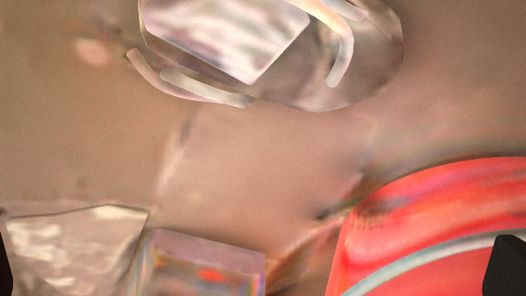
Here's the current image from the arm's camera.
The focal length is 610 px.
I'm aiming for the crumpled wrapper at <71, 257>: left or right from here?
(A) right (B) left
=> B
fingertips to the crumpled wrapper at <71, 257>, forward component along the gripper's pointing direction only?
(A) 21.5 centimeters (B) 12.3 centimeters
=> B
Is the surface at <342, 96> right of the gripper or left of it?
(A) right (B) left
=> A
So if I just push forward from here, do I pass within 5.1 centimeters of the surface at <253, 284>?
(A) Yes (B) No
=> B
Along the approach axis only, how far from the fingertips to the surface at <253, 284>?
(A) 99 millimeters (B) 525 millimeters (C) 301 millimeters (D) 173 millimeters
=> A
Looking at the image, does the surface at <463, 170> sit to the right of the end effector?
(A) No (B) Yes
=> B
